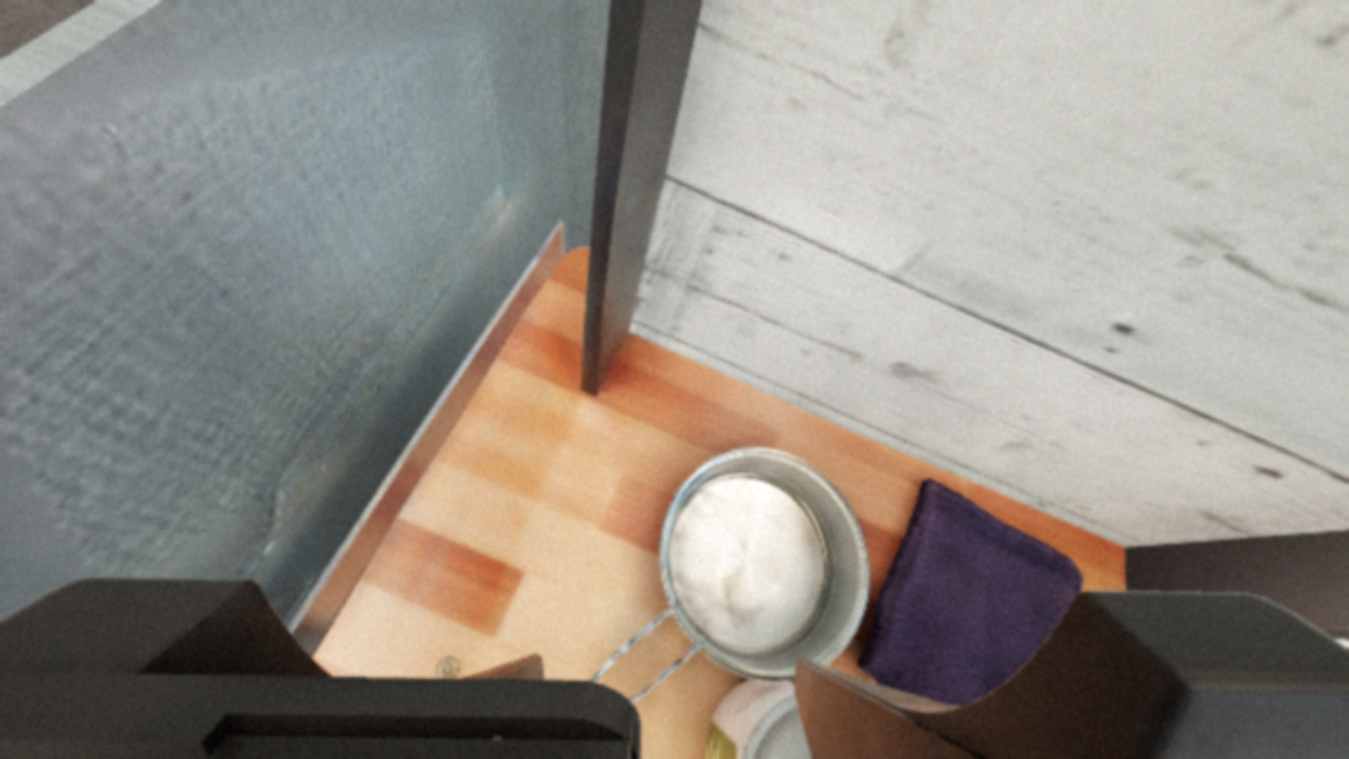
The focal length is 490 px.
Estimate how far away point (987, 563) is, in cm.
26.0
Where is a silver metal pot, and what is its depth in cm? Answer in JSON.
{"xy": [738, 523], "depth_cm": 25.2}
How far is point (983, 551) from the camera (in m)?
0.262
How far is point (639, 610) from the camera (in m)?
0.228
